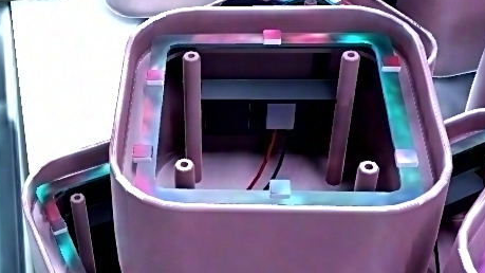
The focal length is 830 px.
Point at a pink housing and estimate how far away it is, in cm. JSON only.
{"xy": [332, 187], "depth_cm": 26.8}
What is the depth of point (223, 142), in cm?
28.4
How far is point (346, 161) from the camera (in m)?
0.276
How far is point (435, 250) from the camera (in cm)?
30.7
